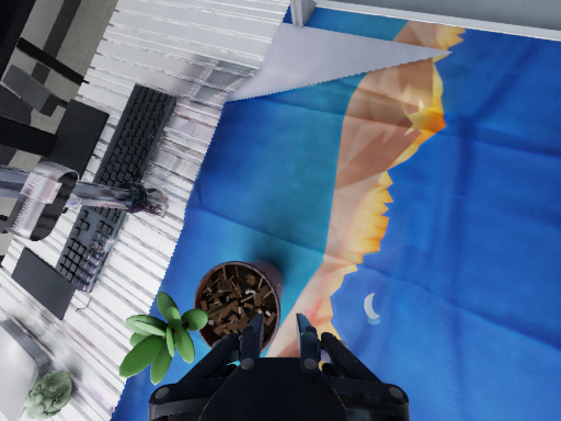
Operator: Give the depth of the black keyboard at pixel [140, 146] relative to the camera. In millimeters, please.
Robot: 378 millimeters.
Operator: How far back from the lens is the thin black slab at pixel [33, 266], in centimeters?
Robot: 42.8 centimeters.
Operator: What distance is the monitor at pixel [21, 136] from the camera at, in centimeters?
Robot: 39.8 centimeters.
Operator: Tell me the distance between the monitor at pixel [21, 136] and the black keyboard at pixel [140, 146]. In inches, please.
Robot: 11.1 inches.
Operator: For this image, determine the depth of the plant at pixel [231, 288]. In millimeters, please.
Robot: 222 millimeters.
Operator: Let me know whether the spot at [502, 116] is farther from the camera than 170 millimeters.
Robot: Yes.
